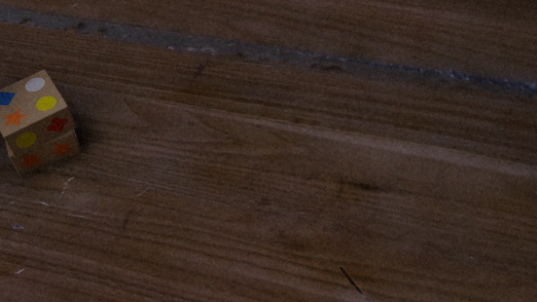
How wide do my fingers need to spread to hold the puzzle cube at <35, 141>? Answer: Approximately 4.9 cm.
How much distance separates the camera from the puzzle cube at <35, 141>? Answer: I'd estimate 43.6 cm.
